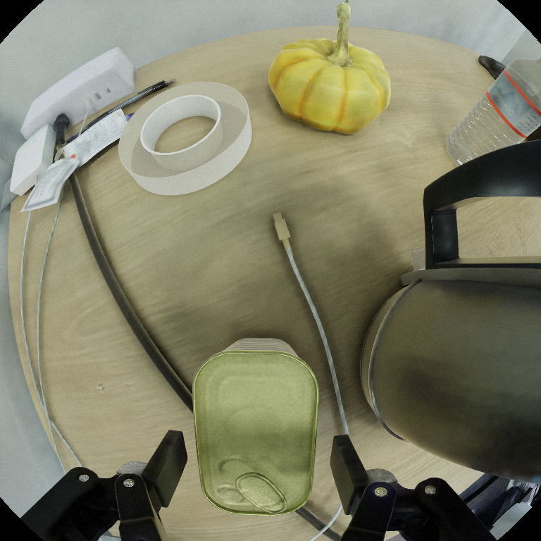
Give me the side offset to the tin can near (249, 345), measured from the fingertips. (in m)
0.005 left
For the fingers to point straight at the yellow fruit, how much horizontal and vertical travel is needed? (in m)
0.052 right / 0.241 up
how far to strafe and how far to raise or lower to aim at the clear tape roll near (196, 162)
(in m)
0.053 left / 0.175 up
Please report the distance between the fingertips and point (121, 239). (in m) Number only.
0.199
